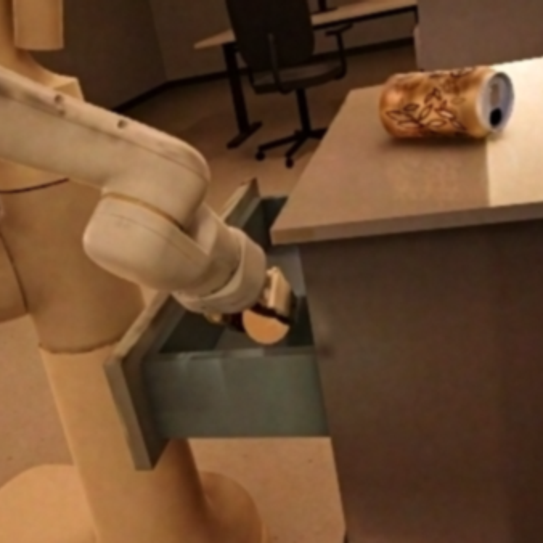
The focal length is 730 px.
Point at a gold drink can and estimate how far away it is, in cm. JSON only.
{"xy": [413, 108], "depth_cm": 70.2}
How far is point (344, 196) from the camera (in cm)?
61.4
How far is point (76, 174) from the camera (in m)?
0.59
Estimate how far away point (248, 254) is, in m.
0.70
